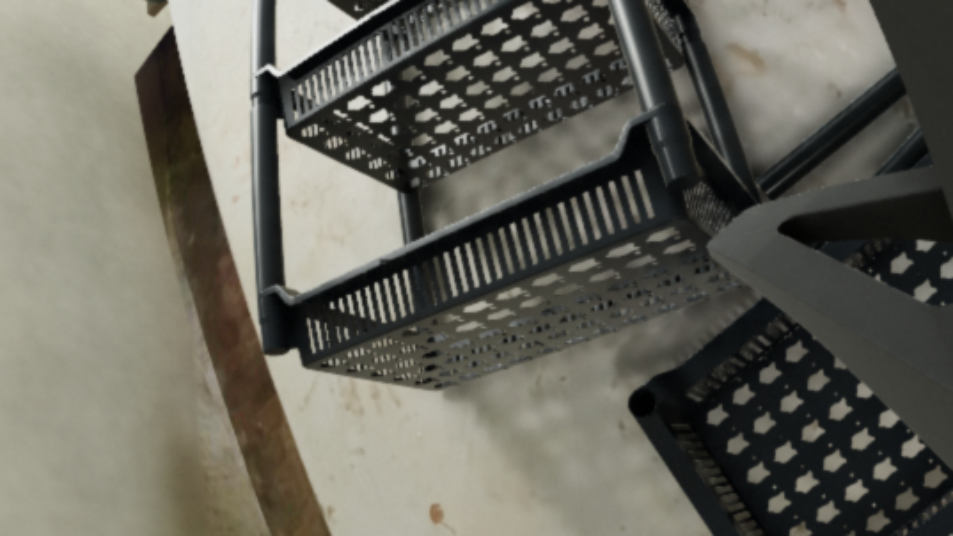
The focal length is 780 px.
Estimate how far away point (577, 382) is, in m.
0.50
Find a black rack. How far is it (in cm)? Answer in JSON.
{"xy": [661, 142], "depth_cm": 31.8}
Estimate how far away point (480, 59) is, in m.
0.60
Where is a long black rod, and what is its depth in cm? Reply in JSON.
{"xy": [813, 149], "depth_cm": 43.9}
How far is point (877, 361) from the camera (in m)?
0.10
